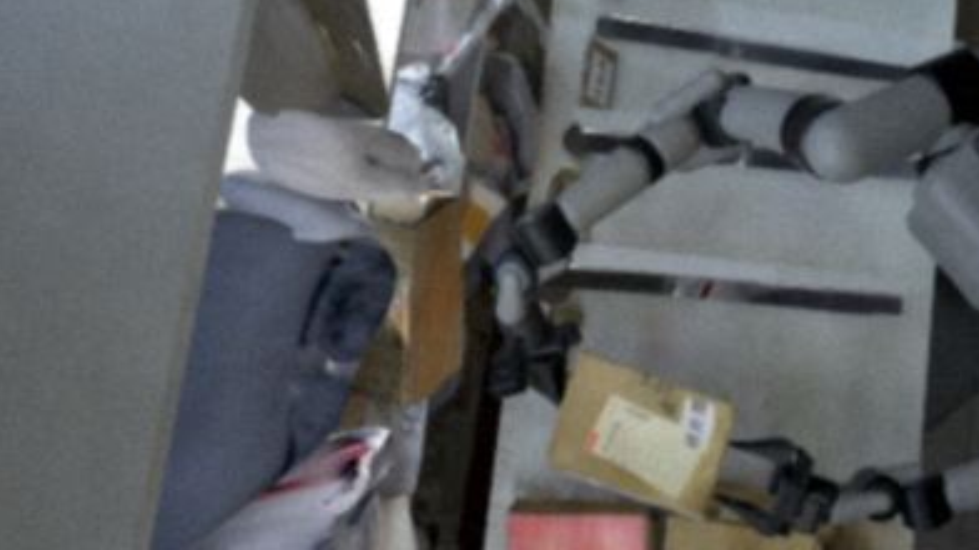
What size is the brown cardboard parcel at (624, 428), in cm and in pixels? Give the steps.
Real size ~ 21.0 cm
Opposite edges: (559, 407), (724, 462)
Apparent size = sqrt((724 - 559)**2 + (462 - 407)**2) = 174 px
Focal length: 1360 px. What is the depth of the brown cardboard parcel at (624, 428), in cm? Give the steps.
Depth = focal length * real size / apparent size = 1360 * 21.0 / 174 = 164.1 cm
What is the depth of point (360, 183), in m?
1.365
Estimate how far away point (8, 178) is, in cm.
103.3
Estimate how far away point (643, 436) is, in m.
1.649
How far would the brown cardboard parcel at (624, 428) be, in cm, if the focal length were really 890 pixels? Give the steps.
Depth = focal length * real size / apparent size = 890 * 21.0 / 174 = 107.4 cm
